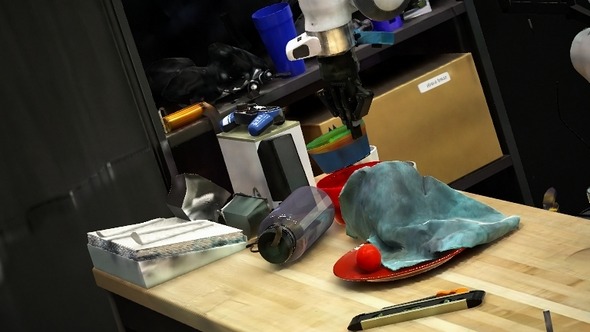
**How far apart, point to point, are the white papers @ 157,250 and the water bottle @ 305,216?
A) 0.54 m B) 0.94 m C) 0.30 m**
C) 0.30 m

**distance from camera to the white papers @ 157,250?
A) 14.77 m B) 6.47 m C) 9.78 m D) 4.29 m**
D) 4.29 m

**Grasp planning: width of the red toy @ 367,262?
A) 0.04 m B) 0.02 m**
A) 0.04 m

